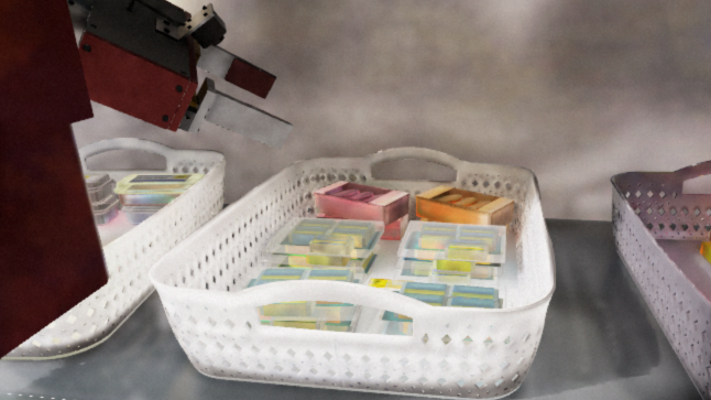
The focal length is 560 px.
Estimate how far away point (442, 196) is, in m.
0.60
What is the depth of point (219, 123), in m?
0.45
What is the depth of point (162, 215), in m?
0.47
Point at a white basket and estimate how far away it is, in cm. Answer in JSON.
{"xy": [198, 319], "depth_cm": 34.2}
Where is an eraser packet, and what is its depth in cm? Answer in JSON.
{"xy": [442, 244], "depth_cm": 48.8}
